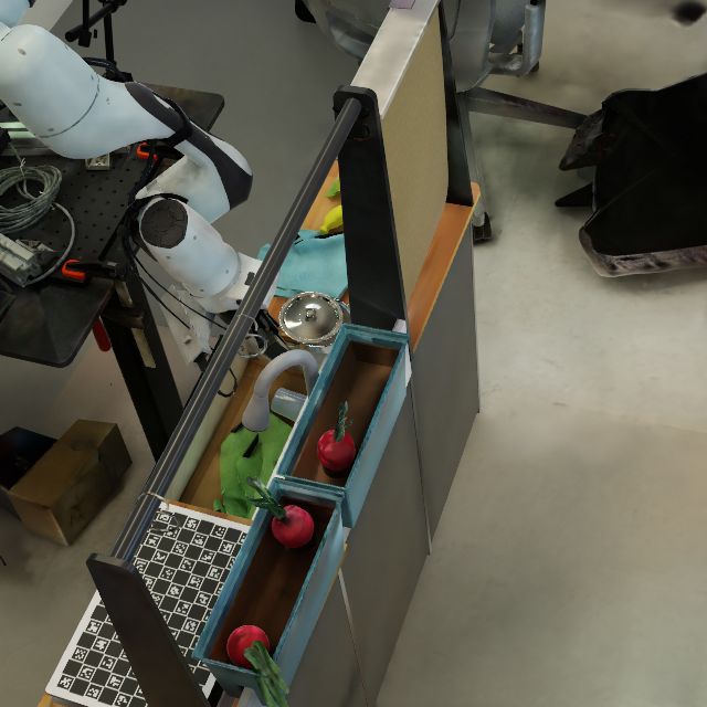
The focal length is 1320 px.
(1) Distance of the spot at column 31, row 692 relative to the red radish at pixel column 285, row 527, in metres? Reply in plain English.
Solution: Going straight from the red radish at pixel column 285, row 527 to the spot at column 31, row 692 covers 0.94 m.
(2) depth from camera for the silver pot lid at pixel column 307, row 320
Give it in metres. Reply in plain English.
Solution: Looking through the camera, the silver pot lid at pixel column 307, row 320 is about 2.01 m away.
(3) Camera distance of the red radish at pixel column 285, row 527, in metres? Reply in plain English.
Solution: By my estimate, the red radish at pixel column 285, row 527 is 1.62 m from the camera.
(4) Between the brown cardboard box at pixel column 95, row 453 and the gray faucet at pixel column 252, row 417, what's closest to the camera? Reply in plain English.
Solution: In the comparison between the brown cardboard box at pixel column 95, row 453 and the gray faucet at pixel column 252, row 417, the closer to the camera is the gray faucet.
